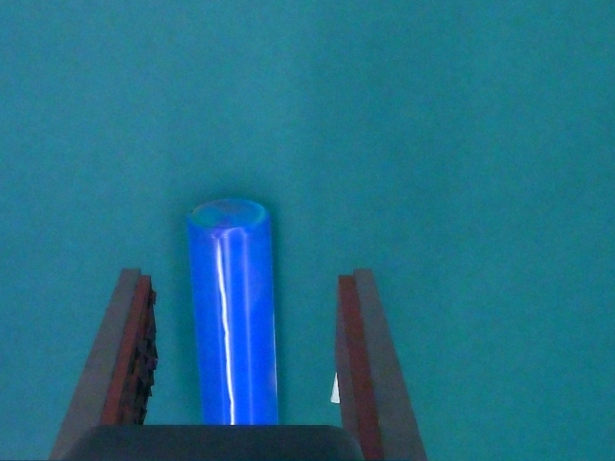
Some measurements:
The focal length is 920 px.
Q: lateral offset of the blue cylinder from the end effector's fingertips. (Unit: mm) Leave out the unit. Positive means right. -5
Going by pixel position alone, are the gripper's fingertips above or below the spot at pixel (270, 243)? below
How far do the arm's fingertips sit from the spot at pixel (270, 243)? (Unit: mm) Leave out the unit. 25
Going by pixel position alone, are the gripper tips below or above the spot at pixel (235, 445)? above
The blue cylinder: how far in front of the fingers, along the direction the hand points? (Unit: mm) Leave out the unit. 17
